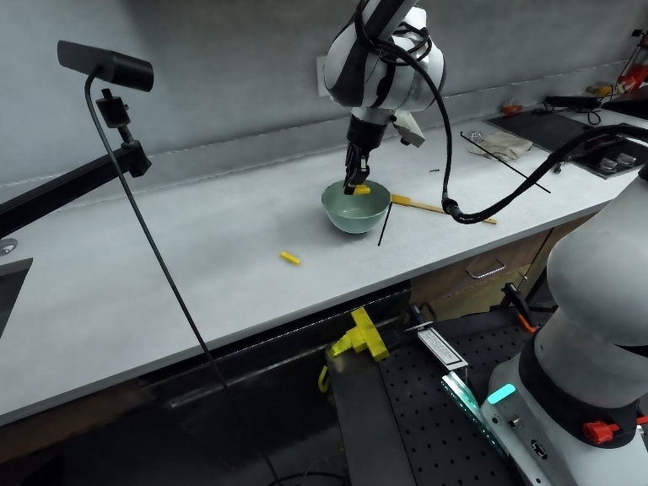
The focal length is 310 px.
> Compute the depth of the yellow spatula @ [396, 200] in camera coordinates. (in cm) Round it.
86 centimeters.
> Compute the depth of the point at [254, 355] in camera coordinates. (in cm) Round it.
65 centimeters.
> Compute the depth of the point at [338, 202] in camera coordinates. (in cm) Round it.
81 centimeters.
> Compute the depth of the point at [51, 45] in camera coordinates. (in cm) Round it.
71 centimeters.
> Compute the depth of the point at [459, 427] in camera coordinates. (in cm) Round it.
50 centimeters.
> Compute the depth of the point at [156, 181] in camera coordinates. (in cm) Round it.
97 centimeters.
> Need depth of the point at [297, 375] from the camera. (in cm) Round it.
79 centimeters.
